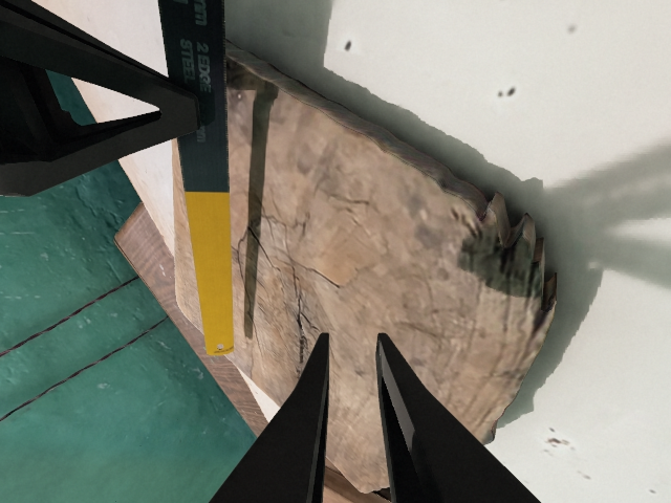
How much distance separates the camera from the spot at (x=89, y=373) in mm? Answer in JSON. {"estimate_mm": 449}
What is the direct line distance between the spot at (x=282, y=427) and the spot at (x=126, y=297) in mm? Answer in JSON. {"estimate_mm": 538}
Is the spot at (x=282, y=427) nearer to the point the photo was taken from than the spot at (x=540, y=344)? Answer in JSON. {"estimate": true}
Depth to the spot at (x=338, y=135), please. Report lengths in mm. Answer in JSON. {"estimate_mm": 142}
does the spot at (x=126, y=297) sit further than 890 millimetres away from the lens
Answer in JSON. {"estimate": false}
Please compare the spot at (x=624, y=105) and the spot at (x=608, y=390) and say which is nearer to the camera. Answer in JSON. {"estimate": "spot at (x=624, y=105)"}
